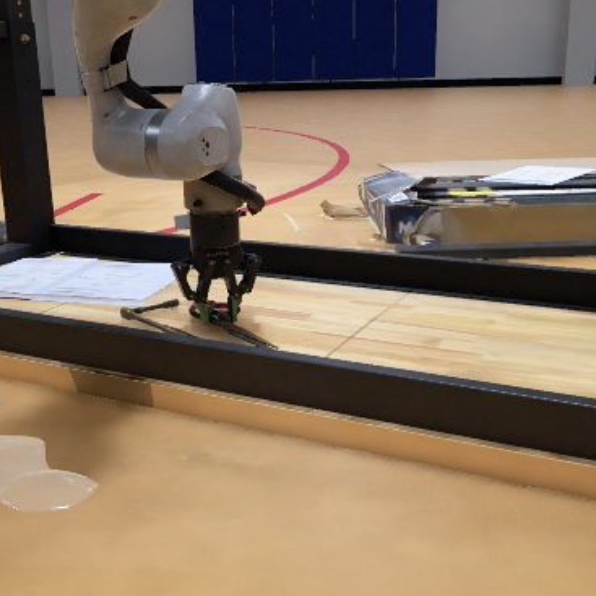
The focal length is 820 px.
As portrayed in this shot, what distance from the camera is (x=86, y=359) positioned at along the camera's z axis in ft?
3.629

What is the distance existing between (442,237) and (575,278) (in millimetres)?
625

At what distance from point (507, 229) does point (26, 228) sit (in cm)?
109.7

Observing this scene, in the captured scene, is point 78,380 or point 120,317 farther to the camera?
point 120,317

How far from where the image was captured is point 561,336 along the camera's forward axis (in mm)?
1213

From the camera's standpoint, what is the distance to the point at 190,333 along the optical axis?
4.088 feet

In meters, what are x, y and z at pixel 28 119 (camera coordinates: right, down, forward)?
(-0.569, -0.377, 1.709)

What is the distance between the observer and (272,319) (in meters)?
1.313

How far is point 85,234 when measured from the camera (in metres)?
1.763

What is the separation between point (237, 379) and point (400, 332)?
33.3cm

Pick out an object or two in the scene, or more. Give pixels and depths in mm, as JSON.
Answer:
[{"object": "white paper", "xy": [567, 172], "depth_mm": 2395}, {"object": "white instruction booklet", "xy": [82, 276], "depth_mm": 1580}, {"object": "clear plastic sheet", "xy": [25, 491], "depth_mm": 837}]

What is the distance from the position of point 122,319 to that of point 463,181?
131.4 centimetres

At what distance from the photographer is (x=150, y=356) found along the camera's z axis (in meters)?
1.056

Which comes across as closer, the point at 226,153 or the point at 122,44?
the point at 122,44

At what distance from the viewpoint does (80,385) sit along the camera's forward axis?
111.0 centimetres

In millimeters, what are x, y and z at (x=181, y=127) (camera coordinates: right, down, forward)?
(-153, -223, 1068)

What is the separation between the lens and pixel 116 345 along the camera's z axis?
42.38 inches

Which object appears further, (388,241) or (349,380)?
(388,241)
